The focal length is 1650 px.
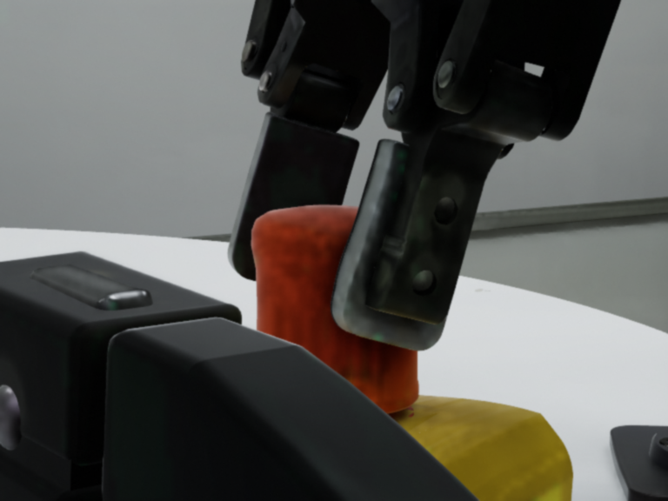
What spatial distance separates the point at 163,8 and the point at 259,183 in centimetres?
162.9

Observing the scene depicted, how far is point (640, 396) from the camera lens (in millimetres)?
621

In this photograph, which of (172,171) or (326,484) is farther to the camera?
(172,171)

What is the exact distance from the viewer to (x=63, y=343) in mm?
140

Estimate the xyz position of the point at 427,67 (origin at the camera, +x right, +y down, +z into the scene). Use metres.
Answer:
(0.017, -0.034, 0.304)

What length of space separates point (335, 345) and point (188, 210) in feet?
5.595

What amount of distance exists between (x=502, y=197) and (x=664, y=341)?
157.2 cm

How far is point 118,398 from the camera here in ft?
0.451

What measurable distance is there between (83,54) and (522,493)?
5.402 ft

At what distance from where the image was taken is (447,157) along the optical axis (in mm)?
305

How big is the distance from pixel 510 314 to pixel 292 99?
41.6cm

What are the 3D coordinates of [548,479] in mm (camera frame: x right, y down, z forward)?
(45, 48, 345)

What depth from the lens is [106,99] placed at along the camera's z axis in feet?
6.377

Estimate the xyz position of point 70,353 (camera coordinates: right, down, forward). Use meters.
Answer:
(-0.022, 0.009, 0.139)

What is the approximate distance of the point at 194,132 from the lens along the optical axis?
2012mm

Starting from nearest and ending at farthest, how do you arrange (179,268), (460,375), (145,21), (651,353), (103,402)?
(103,402) < (460,375) < (651,353) < (179,268) < (145,21)

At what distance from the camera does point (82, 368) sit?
138 millimetres

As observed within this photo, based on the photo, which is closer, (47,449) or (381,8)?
(47,449)

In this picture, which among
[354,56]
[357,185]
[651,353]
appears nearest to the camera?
[354,56]

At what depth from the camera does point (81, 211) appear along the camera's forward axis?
76.61 inches

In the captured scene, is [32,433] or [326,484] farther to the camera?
[32,433]

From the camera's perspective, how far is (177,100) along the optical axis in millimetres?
1994
